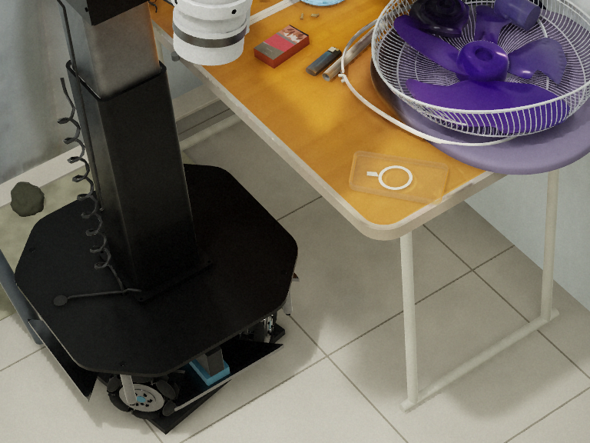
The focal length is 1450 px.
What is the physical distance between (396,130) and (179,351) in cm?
63.3

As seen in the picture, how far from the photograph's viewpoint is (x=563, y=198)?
9.894 ft

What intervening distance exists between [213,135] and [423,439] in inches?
41.19

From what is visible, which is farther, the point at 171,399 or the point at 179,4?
the point at 171,399

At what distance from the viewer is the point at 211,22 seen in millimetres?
2037

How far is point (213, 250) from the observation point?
117.70 inches

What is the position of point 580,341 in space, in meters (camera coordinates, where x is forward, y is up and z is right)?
(3.085, -0.255, 0.608)

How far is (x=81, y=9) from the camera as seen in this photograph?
2.331m

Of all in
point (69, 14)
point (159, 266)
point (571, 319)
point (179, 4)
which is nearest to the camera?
point (179, 4)

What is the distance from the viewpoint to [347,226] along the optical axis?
132.40 inches

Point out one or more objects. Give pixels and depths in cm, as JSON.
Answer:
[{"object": "white guard clamp ring", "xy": [372, 107], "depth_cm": 256.5}, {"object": "red cigarette pack", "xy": [284, 51], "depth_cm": 268.8}, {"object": "white fan guard", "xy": [402, 97], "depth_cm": 247.6}, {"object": "purple cylinder", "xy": [518, 13], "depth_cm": 265.1}, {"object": "clear phone case", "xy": [430, 174], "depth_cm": 246.7}, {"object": "purple fan impeller", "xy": [475, 77], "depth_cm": 255.0}]

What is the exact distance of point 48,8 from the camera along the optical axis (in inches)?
129.80

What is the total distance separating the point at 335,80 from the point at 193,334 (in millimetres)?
582

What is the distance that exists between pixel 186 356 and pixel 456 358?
0.618 m

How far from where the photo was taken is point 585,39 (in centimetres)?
265.7

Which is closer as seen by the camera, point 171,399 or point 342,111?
point 342,111

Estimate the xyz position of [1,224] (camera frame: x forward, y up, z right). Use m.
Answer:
(3.437, -0.008, -0.696)

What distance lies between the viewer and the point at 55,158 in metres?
3.574
